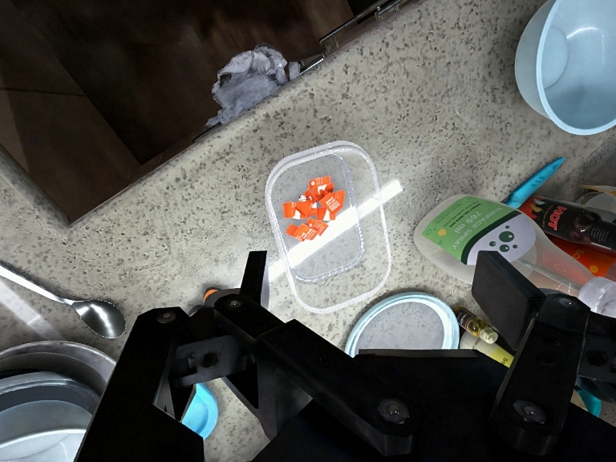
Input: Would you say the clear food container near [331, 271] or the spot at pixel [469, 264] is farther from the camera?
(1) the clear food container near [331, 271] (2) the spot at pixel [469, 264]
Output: (1) the clear food container near [331, 271]
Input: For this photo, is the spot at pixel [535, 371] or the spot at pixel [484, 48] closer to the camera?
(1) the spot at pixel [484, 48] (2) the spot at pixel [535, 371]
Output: (2) the spot at pixel [535, 371]
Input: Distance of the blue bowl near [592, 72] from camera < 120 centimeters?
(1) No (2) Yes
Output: (2) Yes
